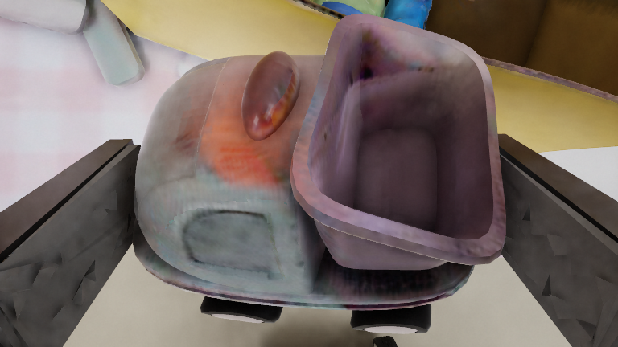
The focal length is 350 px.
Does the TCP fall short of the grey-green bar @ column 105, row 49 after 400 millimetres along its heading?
no
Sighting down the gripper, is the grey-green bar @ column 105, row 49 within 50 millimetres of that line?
no
